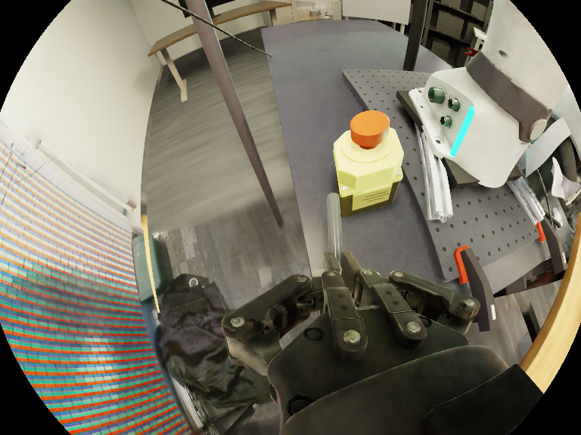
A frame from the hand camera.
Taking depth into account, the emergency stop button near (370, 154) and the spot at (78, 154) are 149.4 centimeters apart.
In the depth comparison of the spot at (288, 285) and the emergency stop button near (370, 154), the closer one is the spot at (288, 285).
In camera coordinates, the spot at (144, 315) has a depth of 85.3 centimeters.
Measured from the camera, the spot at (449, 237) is 20.9 centimeters away.
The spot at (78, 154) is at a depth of 77.4 centimeters.
